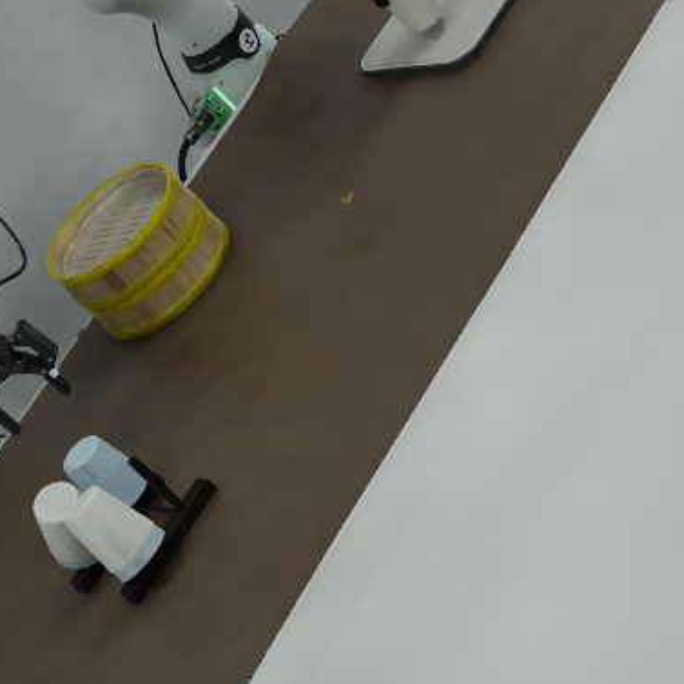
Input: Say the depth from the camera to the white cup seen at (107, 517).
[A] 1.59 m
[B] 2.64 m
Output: B
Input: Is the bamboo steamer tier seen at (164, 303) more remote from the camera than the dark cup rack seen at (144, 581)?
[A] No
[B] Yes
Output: B
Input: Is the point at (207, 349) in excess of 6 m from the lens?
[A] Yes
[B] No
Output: B
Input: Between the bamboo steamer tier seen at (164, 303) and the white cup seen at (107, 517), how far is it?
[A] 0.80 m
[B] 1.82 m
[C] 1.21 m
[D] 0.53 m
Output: D
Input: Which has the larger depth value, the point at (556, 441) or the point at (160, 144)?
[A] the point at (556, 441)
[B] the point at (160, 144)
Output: B
